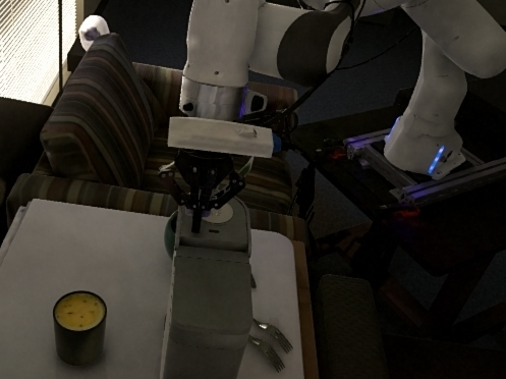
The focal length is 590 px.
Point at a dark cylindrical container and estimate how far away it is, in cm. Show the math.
Location: (89, 320)
Opposite edges: (79, 290), (79, 365)
Size in the image = 365 − 290 = 75 px
Real size ≈ 12.8 cm
Depth = focal length × real size / size in the image = 590 × 12.8 / 75 = 100.7 cm
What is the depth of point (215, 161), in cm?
82.2
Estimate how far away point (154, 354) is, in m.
1.062
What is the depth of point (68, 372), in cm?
101.0
